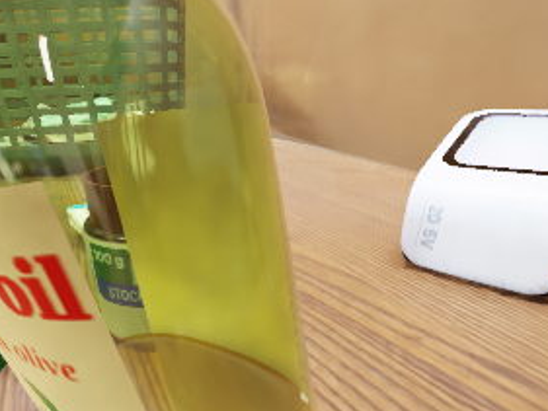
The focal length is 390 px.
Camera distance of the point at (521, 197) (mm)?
It's 234 mm away.
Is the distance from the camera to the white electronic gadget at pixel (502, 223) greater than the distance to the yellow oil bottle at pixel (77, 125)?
Yes
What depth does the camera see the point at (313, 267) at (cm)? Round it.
Maybe 27 cm.
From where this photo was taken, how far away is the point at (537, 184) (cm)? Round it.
Depth: 24 cm.
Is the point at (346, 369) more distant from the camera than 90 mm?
Yes
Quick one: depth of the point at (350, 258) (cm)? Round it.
Estimated at 29 cm.
